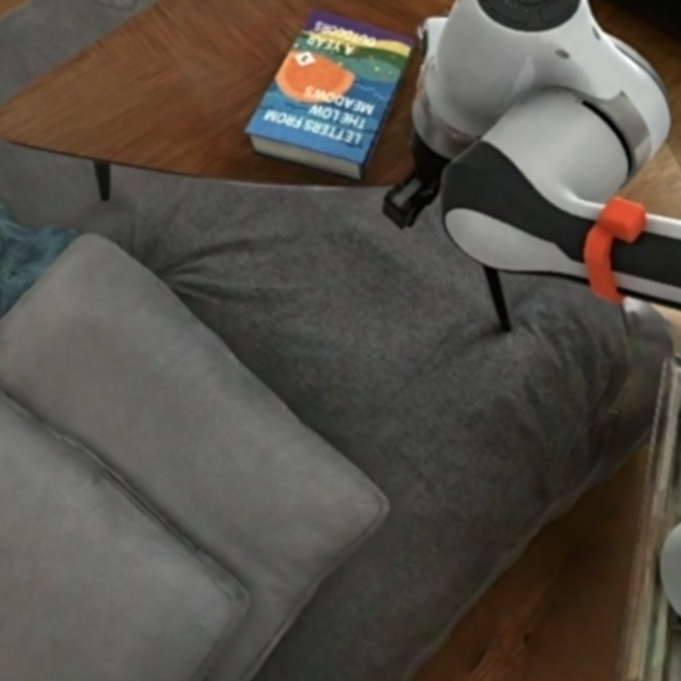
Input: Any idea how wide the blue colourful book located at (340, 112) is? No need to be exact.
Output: 17 cm
